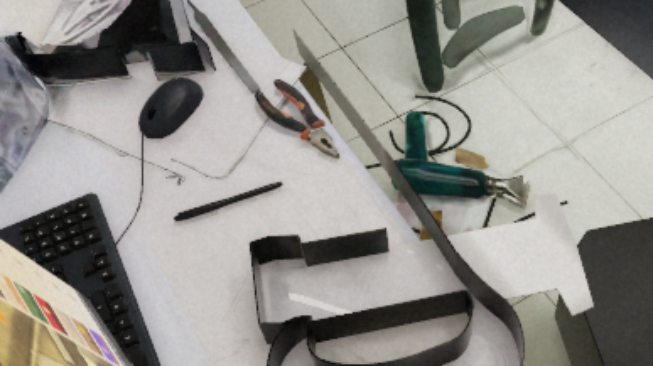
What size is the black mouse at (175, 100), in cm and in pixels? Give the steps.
Real span ~ 10.3 cm
Opposite edges: (143, 133), (195, 81)
Span in the image = sqrt((195 - 143)**2 + (133 - 81)**2) = 74 px
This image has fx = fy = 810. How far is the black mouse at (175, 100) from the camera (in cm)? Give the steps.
Distance = focal length * real span / span in the image = 810 * 10.3 / 74 = 112.7 cm
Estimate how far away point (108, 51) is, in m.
1.130
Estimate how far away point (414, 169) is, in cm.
187.4
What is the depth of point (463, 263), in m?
0.909
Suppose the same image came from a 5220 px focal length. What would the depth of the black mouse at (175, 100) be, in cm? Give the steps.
Distance = focal length * real span / span in the image = 5220 * 10.3 / 74 = 726.6 cm
